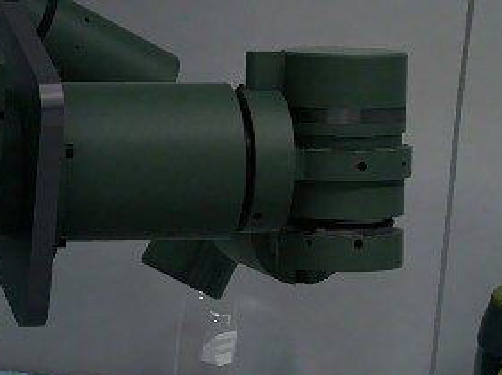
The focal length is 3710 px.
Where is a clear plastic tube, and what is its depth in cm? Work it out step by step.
Position in the image: (193, 372)
Edge pixels: (176, 360), (231, 365)
Apparent span = sqrt((231 - 176)^2 + (365 - 360)^2) = 55 px
Physical span: about 4.6 cm
Depth = focal length * physical span / apparent span = 3710 * 4.6 / 55 = 310.3 cm
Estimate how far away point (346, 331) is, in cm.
318.6
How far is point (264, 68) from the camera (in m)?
2.52
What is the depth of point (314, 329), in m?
3.19
